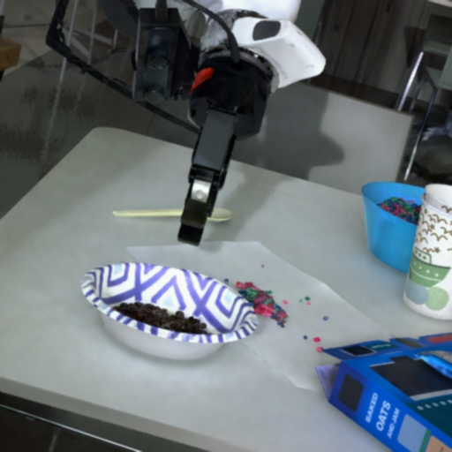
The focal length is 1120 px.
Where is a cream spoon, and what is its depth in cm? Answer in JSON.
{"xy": [142, 214], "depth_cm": 122.5}
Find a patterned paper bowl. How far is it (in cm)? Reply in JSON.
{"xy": [187, 295], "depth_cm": 100.7}
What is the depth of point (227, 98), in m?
1.057
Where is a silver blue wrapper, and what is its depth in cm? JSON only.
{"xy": [443, 364], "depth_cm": 92.1}
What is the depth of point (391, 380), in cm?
88.9
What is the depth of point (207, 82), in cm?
107.2
